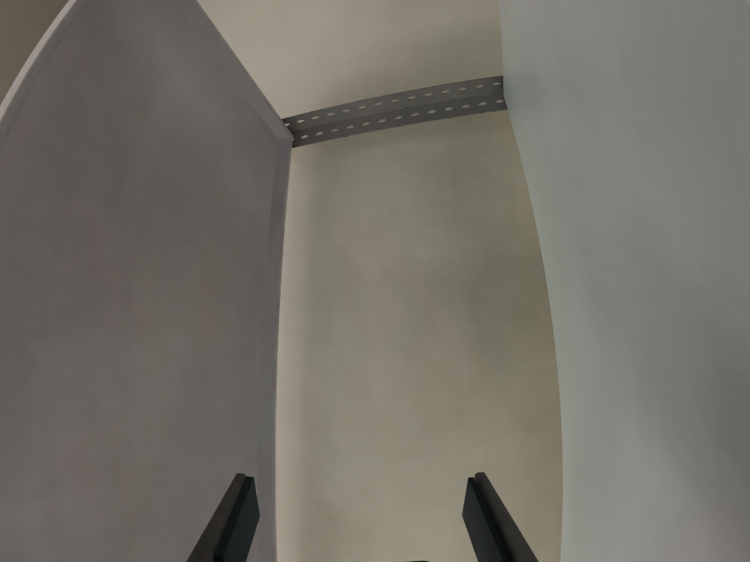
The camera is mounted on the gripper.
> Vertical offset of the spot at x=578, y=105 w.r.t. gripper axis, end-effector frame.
Up: 17.7 centimeters
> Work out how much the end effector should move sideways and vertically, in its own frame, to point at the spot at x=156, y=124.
Left: 20.0 centimeters, then up: 19.5 centimeters
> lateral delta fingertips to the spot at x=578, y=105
Right: 14.2 centimeters
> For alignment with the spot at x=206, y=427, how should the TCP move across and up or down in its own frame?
Left: 15.7 centimeters, then down: 11.5 centimeters
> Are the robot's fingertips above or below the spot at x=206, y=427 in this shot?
Below
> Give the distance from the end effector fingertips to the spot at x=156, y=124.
36.5 centimeters
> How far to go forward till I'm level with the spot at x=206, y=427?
22.9 centimeters
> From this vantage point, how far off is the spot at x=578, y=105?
22.0 centimeters
